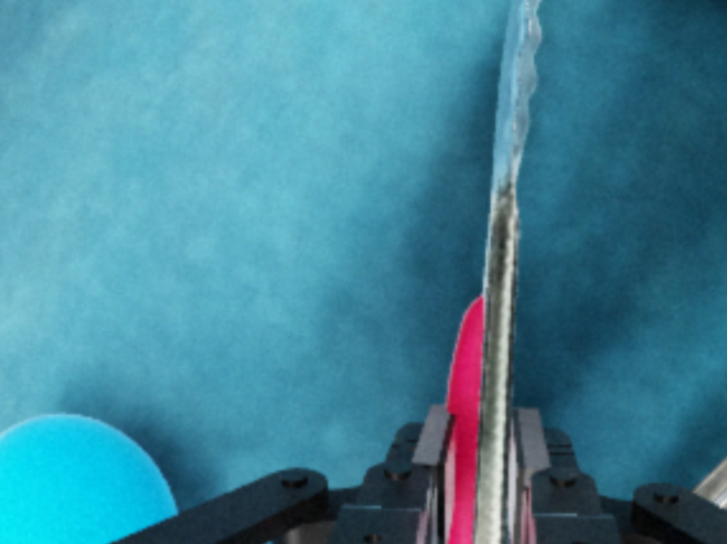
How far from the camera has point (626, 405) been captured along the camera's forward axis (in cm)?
16.7

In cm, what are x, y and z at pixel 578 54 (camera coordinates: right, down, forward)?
(6.1, -6.7, 17.5)

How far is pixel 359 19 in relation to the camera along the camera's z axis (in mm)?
182

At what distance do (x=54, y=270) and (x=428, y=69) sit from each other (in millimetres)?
128

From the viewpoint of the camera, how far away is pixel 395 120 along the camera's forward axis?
17.9cm

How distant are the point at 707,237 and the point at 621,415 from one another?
0.06m

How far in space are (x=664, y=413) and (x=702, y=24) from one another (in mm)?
125

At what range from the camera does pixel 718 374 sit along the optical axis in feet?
0.54

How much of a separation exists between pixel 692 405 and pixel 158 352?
0.520 feet

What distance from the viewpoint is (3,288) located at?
18.8 centimetres

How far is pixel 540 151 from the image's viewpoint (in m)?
0.17

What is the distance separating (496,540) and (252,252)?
101 mm

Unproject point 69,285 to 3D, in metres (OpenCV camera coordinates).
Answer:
(-0.092, 0.002, 0.185)

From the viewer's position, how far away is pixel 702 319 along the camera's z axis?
16.6 centimetres

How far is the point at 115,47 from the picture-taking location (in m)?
0.19

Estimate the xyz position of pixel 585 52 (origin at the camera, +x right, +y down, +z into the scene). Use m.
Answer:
(0.063, -0.068, 0.175)

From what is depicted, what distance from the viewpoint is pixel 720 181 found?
168mm

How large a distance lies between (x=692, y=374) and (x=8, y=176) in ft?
0.74
